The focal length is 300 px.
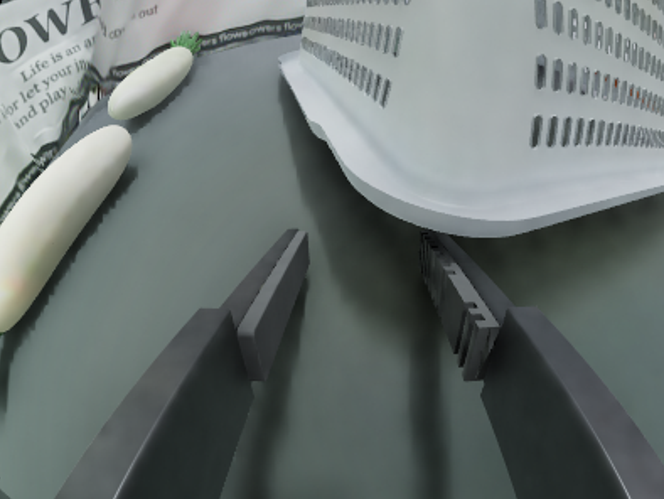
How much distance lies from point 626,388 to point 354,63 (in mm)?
163

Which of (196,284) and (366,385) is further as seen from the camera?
(196,284)

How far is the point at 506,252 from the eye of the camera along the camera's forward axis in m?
0.104

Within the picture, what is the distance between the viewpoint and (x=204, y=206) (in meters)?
0.130

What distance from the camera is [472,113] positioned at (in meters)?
0.062

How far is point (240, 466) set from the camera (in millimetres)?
67

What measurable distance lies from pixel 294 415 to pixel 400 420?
0.030m

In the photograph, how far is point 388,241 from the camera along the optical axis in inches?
4.34

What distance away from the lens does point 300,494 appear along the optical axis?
0.202 ft

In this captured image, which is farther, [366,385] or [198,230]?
[198,230]

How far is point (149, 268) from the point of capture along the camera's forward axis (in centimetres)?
11.1

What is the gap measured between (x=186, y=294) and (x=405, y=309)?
79 mm

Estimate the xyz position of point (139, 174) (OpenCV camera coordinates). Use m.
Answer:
(-0.119, -0.047, 0.156)

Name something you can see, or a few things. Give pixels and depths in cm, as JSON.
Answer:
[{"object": "white radish", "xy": [32, 236], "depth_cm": 9.3}, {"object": "white plastic basket", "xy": [476, 10], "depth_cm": 4.9}]

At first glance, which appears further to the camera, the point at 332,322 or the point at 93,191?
the point at 93,191

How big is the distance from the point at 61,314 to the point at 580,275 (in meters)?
0.232

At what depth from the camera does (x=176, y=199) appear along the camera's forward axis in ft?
0.446

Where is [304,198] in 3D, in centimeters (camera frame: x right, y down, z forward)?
(-1.2, -2.2, 12.7)
